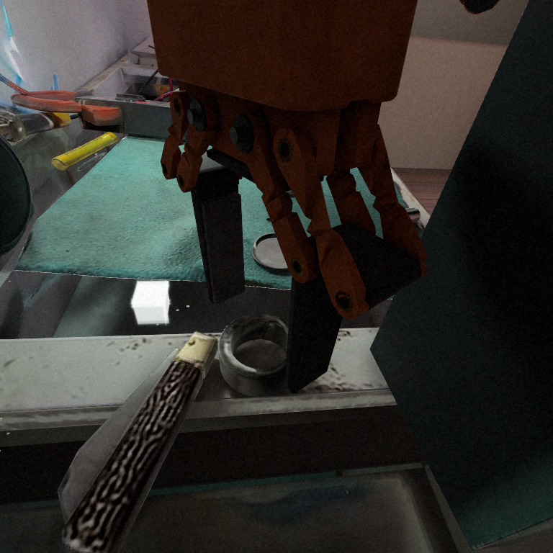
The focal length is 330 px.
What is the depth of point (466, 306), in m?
0.122
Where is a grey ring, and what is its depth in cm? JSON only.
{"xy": [255, 380], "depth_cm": 15.7}
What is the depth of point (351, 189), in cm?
10.7
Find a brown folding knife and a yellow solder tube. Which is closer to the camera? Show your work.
Brown folding knife: pixel (94, 474), depth: about 13.1 cm
Yellow solder tube: pixel (78, 154), depth: about 34.2 cm
Depths: 13.1 < 34.2
Answer: brown folding knife
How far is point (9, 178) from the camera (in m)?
0.215
